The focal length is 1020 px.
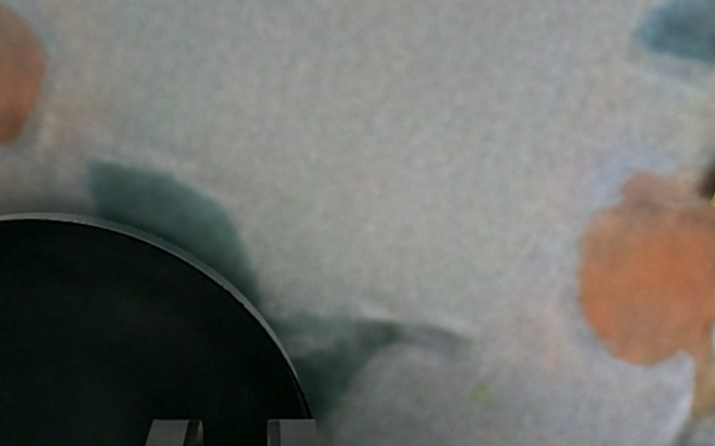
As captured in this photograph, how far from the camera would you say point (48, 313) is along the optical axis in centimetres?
15.4

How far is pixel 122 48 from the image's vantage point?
152 millimetres

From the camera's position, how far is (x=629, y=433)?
173 mm

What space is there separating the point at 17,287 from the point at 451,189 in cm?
6.9

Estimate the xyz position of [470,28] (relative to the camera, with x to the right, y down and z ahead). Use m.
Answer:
(0.017, -0.029, 0.156)

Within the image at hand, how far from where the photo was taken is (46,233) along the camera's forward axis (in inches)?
6.01

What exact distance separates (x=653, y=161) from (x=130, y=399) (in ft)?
0.293

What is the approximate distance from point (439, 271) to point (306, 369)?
27 mm

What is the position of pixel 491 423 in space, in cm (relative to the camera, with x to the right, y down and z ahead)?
(2.2, 3.3, 17.0)

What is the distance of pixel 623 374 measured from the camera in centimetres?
17.0

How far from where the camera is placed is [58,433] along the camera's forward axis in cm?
15.8

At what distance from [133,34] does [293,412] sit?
0.064 metres

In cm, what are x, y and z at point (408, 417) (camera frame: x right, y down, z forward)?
(0.8, 3.2, 16.9)

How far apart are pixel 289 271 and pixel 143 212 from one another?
2.5cm

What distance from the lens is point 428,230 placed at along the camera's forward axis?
6.38 inches

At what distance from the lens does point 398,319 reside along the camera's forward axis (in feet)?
0.541

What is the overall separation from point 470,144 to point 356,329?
3.4 cm

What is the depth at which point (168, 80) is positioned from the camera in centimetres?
15.3
